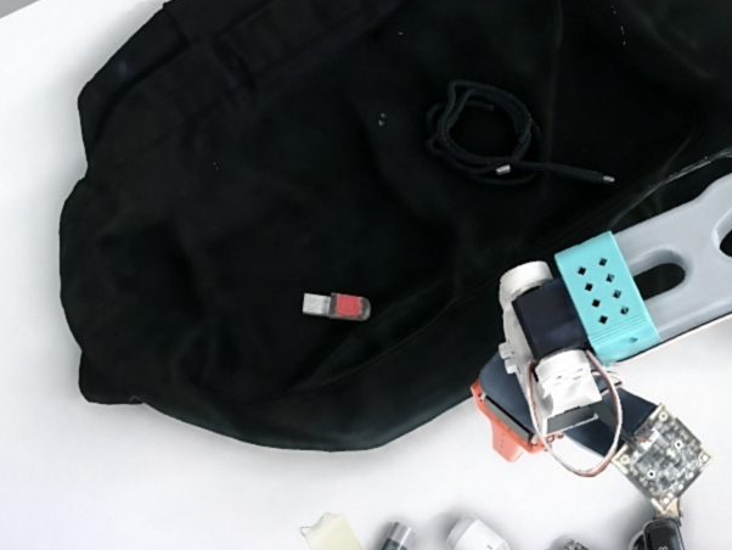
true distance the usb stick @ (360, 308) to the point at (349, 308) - 0.7 cm.
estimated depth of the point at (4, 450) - 93.8 cm.
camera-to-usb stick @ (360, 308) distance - 92.0 cm.
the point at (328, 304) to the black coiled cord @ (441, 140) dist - 12.5 cm.
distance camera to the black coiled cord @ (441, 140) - 94.6 cm.
